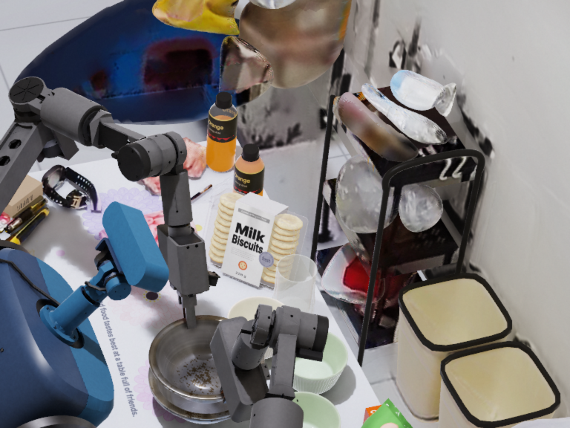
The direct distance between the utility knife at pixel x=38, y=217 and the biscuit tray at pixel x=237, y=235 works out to 0.39 metres.
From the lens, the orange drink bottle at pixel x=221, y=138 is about 2.97 metres away.
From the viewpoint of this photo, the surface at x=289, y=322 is 2.17 metres away.
